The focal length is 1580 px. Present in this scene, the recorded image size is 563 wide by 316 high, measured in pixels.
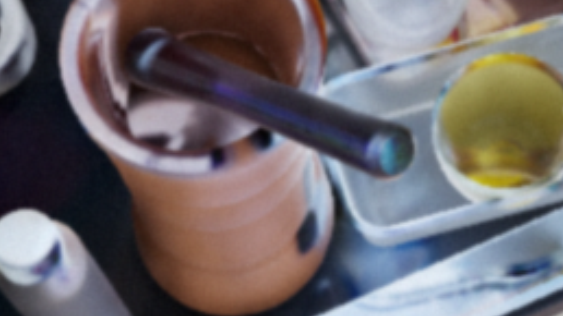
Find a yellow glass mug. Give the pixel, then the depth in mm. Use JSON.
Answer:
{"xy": [492, 114], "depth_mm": 957}

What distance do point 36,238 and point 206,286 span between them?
0.16 metres

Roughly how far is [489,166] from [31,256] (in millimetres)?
313

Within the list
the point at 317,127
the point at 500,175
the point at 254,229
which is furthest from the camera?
the point at 500,175

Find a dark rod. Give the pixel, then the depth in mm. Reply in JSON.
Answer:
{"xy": [345, 142], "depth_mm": 682}

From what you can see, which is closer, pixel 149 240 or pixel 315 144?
pixel 315 144

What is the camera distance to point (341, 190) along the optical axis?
90.1 centimetres

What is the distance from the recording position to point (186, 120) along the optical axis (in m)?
0.84

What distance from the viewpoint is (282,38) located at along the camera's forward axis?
0.82 meters

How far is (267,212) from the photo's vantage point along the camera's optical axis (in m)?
0.85

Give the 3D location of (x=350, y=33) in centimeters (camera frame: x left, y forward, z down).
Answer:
(-4.3, 98.7, -7.7)

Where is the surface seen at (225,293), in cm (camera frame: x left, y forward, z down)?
(3.2, 90.5, 7.8)

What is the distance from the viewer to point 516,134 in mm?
958

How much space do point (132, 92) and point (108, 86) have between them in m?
0.03

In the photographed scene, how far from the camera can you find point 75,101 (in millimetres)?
768

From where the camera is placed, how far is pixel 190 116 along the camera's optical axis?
2.754ft

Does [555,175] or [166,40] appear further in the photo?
[555,175]

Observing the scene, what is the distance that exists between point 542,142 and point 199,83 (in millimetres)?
266

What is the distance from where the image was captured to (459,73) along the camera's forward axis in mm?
908
